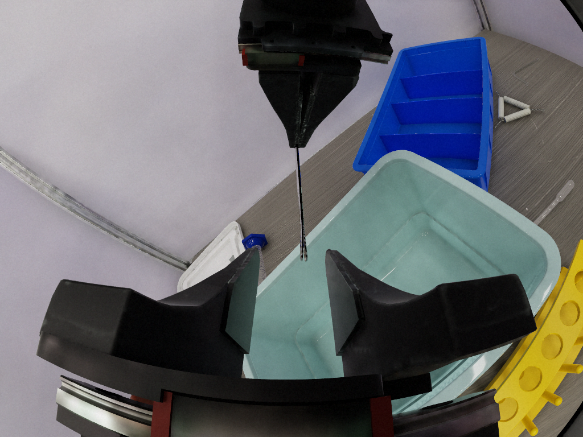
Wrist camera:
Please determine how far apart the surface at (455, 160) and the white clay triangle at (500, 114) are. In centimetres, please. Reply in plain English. 12.9cm
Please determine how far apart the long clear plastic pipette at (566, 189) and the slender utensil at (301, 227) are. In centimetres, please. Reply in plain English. 35.8cm
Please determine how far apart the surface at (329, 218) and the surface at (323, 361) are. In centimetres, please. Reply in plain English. 21.4cm
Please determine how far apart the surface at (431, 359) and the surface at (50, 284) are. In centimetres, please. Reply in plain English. 71.6cm
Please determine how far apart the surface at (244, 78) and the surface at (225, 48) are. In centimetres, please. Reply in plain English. 7.9cm
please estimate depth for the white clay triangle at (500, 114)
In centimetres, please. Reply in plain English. The camera is 30.7cm from the white clay triangle at (500, 114).
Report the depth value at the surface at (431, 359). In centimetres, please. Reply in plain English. About 3.5cm.
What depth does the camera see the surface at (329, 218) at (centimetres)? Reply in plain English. I'd estimate 27.2cm.
